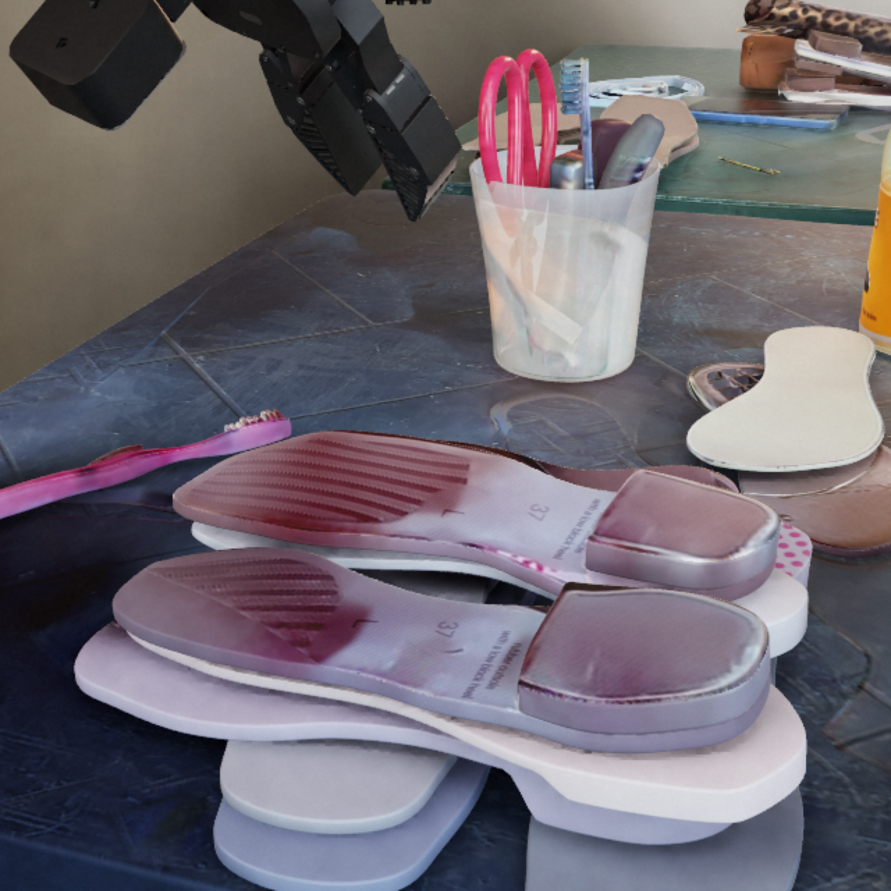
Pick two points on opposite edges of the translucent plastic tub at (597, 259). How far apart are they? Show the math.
Actual span ≈ 9.2 cm
Edges: (484, 262), (644, 272)
Span in the image = √((644 - 484)² + (272 - 262)²) = 160 px
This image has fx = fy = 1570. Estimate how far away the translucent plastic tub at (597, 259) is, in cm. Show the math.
Depth = focal length · actual span / span in the image = 1570 · 9.2 / 160 = 90.3 cm
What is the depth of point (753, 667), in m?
0.49
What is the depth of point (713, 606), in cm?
52.9
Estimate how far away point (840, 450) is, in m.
0.79
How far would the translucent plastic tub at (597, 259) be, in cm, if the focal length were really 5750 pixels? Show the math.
Depth = focal length · actual span / span in the image = 5750 · 9.2 / 160 = 330.6 cm
